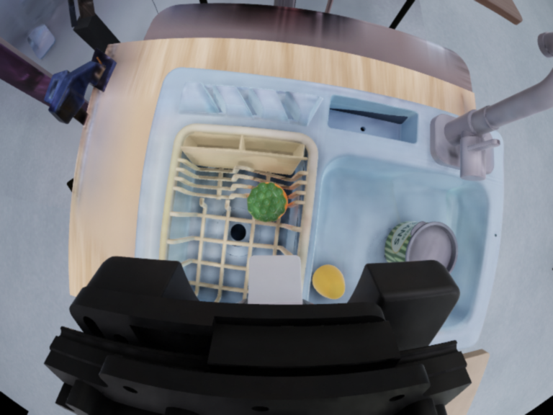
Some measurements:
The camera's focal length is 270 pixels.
1. Find the distance between the surface at <393, 256> and the camera.
A. 263 mm
B. 186 mm
A
2. The blue clamp seen at <70, 95> or the grey faucet knob seen at <477, 146>, which one's closer?
A. the grey faucet knob
B. the blue clamp
A
3. Do you think the grey faucet spout seen at <531, 101> or the yellow dish rack seen at <221, 138> is closer to the camera?
A. the grey faucet spout
B. the yellow dish rack
A
4. What is the distance between the blue clamp seen at <70, 95> and the yellow egg-shaped toy seen at <329, 274>, measured point to point?
A. 226 mm
B. 371 mm
B
5. The surface at <292, 246> — depth?
A. 644 mm
B. 146 mm
C. 239 mm
D. 393 mm
C
6. Does the yellow egg-shaped toy seen at <329, 274> or the surface at <289, 344> sit farther from the camera?
A. the yellow egg-shaped toy seen at <329, 274>
B. the surface at <289, 344>
A
7. Tell me the distance from the viewpoint to the surface at <394, 141>.
A. 50 mm
B. 108 mm
C. 234 mm
D. 507 mm
C
8. Give me the direct distance from the surface at <289, 344> to the yellow dish rack seen at <221, 138>.
A. 857 mm
B. 549 mm
C. 226 mm
D. 352 mm
C
